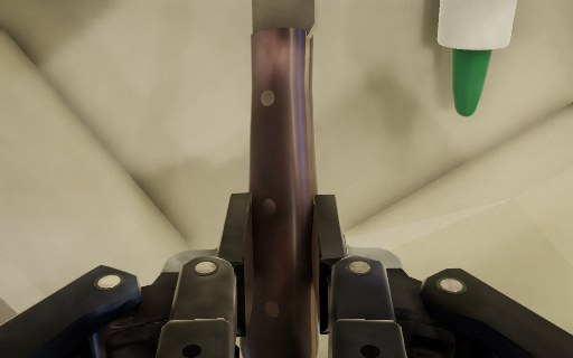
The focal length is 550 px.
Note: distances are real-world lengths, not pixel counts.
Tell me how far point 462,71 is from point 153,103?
0.132m

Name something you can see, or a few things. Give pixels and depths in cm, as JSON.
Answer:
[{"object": "white glue bottle", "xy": [489, 18], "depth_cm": 19.0}]

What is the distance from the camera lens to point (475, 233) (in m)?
0.210

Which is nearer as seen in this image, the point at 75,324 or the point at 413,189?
the point at 75,324

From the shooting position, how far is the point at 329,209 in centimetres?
14.5

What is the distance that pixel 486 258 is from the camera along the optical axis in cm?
19.5

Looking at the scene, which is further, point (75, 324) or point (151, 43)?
point (151, 43)

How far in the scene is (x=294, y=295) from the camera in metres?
0.149

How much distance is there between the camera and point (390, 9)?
0.230 metres

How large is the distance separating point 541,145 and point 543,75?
0.033 meters

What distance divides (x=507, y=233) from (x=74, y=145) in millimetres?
177

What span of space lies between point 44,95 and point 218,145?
0.254 feet

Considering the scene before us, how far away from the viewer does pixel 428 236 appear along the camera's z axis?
227 millimetres

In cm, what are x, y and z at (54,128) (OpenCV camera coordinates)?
(-9.6, -2.1, 22.7)

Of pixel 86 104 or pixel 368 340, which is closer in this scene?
pixel 368 340

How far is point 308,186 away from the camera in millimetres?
151

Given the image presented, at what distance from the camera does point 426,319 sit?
0.108 meters

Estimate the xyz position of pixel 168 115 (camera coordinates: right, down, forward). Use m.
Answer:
(-0.053, -0.029, 0.249)
